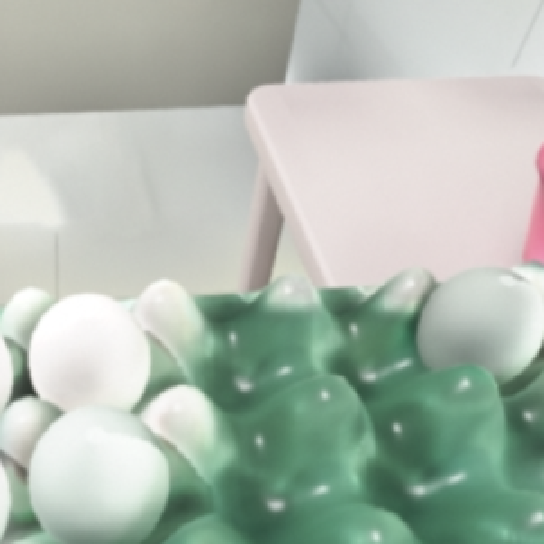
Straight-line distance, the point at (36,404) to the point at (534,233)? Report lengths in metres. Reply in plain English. Taking depth into account, the point at (36,404) and the point at (534,233) are 0.334 meters apart.
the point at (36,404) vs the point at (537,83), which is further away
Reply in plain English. Seen from the camera, of the point at (36,404) and the point at (537,83) the further one is the point at (537,83).
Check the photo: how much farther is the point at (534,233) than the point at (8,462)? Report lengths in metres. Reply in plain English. The camera's distance to the point at (534,233) is greater than its distance to the point at (8,462) by 0.240 meters.
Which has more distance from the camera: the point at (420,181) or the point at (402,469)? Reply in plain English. Seen from the camera, of the point at (402,469) and the point at (420,181) the further one is the point at (420,181).
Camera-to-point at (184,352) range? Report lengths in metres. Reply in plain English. The camera is separated from the point at (184,352) by 0.239 meters.
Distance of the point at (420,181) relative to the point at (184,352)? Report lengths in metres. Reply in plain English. A string stretched from the point at (184,352) to the point at (420,181) would measure 0.322 meters.
